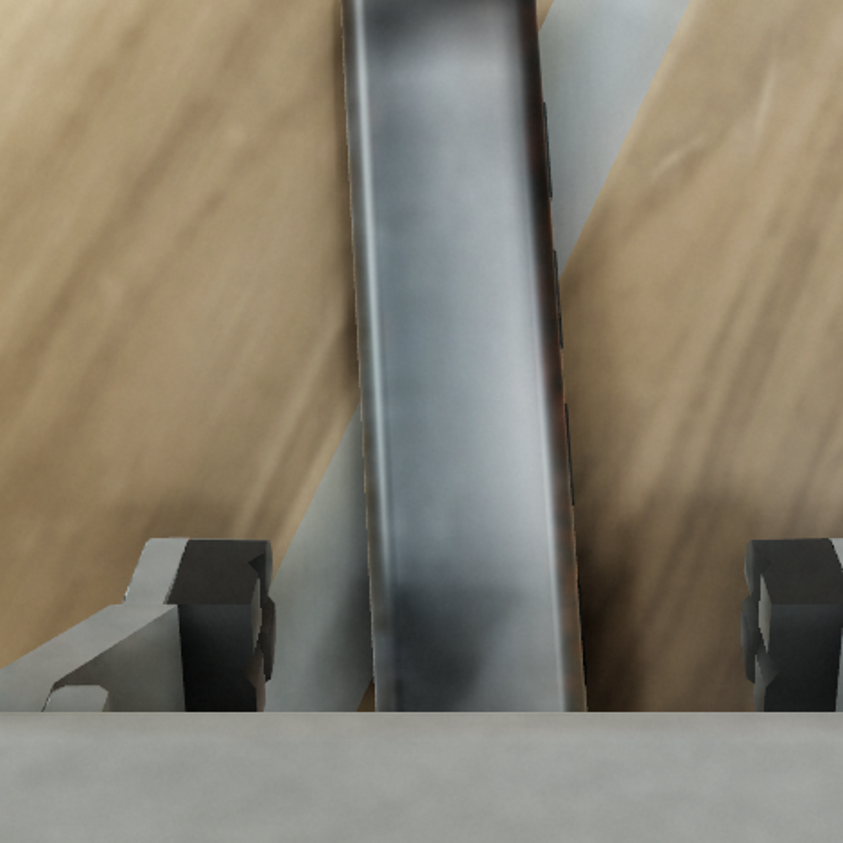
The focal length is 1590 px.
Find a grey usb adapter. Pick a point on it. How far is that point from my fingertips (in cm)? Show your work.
Where the fingertips would meet: at (508, 581), depth ≈ 19.8 cm
Grey usb adapter: at (495, 424), depth ≈ 21.2 cm
Ahead = object depth − fingertip depth = 21.2 − 19.8 = 1.4 cm
Right of the fingertips ≈ -0.1 cm
Down from the fingertips ≈ -1.8 cm
Distance = √(ahead² + right² + down²) = √(1.4² + (-0.1)² + (-1.8)²) = 2.3 cm
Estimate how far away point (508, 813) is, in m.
0.131
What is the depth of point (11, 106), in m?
0.229
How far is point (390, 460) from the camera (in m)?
0.210
